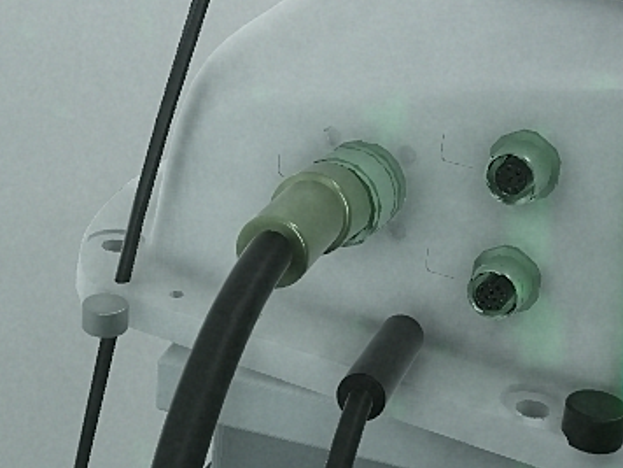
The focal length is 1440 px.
> In the actual world, the spot at pixel (170,211) is how far from the spot at pixel (608,51)?
Options: 7 cm | 13 cm
13 cm
> Depth check: which is nearer the camera, the spot at pixel (608,51) or the spot at pixel (170,211)?
Options: the spot at pixel (608,51) | the spot at pixel (170,211)
the spot at pixel (608,51)
> Distance between the spot at pixel (622,332) and the spot at pixel (434,300) please
Roughly is fine.
5 cm.
> Length of the straight line joining the spot at pixel (401,379) and the spot at pixel (529,165)?
Options: 6 cm | 4 cm
6 cm
> How far back from the lens is the spot at pixel (429,83)?
Options: 17 cm | 73 cm | 154 cm | 35 cm
35 cm
